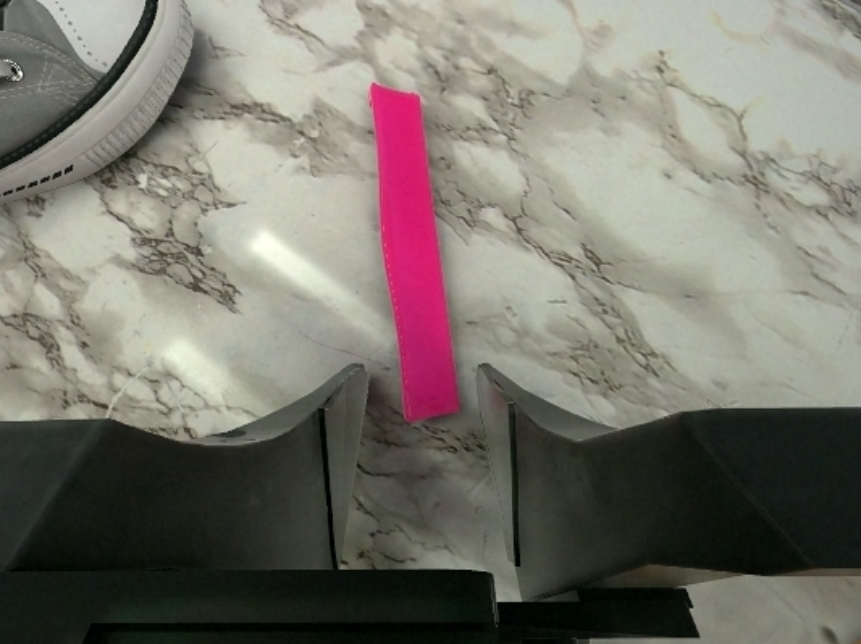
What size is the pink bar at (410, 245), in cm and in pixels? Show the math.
Real size ~ 15.7 cm
Edges: (390, 88), (432, 416)
Size in pixels = sqrt((432 - 390)**2 + (416 - 88)**2) = 331 px
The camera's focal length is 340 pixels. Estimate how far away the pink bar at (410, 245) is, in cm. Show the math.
Depth = focal length * real size / size in pixels = 340 * 15.7 / 331 = 16.1 cm
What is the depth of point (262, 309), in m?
0.168
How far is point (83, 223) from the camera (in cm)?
17.8
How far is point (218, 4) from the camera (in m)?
0.197
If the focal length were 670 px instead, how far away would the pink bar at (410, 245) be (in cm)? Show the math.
Depth = focal length * real size / size in pixels = 670 * 15.7 / 331 = 31.8 cm
